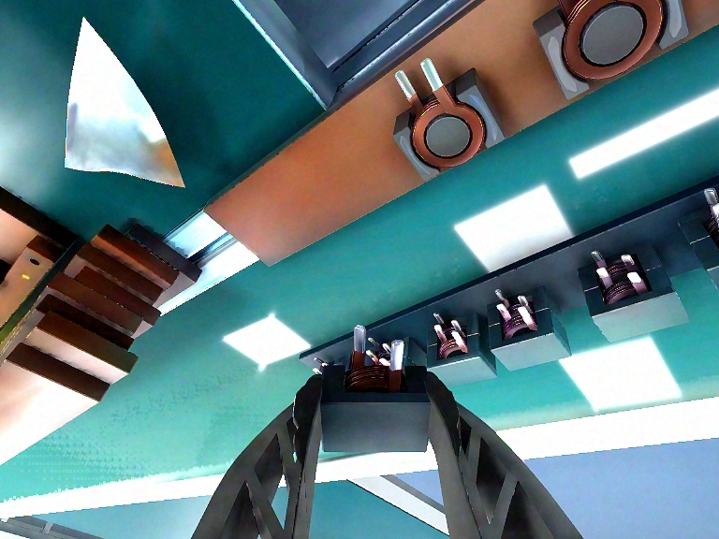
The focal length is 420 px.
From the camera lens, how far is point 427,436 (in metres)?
0.126

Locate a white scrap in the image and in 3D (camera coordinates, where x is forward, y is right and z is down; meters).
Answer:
[125, 130], at (0.169, -0.095, -0.056)

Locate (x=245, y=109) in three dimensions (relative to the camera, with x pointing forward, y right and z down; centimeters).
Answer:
(17.9, -4.9, -6.9)

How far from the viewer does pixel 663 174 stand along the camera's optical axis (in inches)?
6.79

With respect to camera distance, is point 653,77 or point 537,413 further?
point 537,413

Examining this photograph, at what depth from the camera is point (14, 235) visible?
24.6cm

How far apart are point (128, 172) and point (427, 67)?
135 mm

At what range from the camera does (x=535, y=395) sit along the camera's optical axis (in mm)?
310

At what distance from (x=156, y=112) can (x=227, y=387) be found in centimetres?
26.3

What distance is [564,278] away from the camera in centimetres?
21.3

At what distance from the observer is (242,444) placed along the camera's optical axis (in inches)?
18.96

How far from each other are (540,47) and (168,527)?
1158 millimetres

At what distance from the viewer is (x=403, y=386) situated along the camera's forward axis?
0.419ft

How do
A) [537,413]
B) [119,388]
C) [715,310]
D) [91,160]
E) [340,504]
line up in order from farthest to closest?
[340,504] > [119,388] > [537,413] > [715,310] > [91,160]

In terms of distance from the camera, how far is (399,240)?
0.220 m

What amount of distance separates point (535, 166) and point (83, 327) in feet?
0.759

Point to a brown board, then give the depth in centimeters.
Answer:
(60, 389), 21.2 centimeters

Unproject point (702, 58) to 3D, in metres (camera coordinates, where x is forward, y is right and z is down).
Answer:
(0.141, 0.116, -0.072)

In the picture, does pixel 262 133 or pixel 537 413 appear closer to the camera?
pixel 262 133
